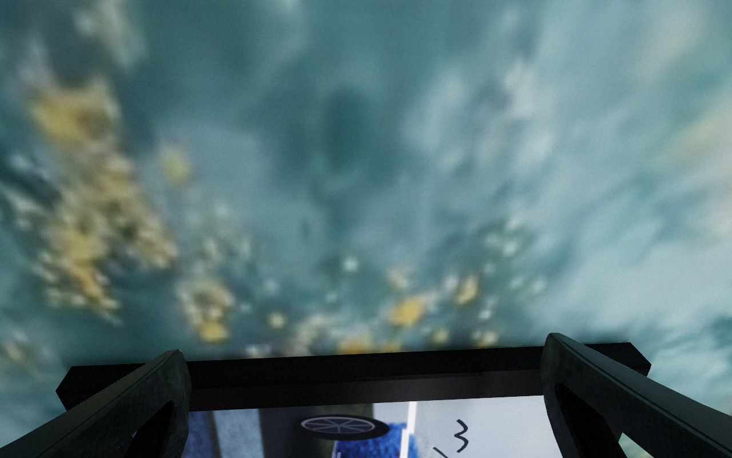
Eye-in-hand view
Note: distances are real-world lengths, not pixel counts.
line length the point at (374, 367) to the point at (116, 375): 10.1 cm
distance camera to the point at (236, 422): 15.2 cm
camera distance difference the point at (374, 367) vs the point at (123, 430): 6.9 cm
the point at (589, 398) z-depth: 7.6 cm
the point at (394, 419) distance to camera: 15.5 cm
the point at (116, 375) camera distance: 13.7 cm
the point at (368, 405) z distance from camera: 15.0 cm
